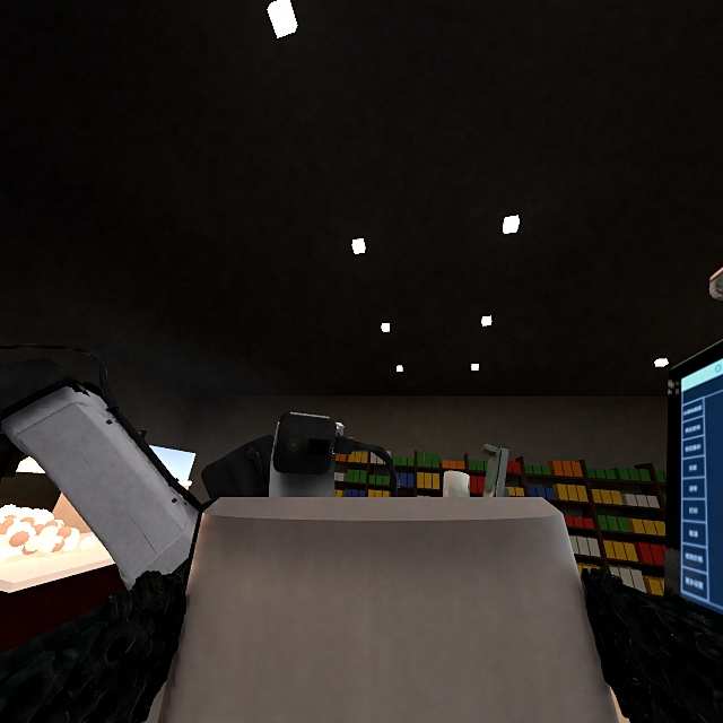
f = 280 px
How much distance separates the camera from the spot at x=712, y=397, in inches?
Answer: Its depth is about 11 in.
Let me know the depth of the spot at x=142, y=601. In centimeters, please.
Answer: Roughly 5 cm from the viewpoint.
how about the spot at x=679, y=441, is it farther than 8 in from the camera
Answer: Yep.
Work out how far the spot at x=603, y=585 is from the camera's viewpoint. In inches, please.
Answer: Close to 2 in.
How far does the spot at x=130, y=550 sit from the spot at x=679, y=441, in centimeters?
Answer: Around 55 cm, point to point.
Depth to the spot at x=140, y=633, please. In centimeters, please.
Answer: About 5 cm from the camera.
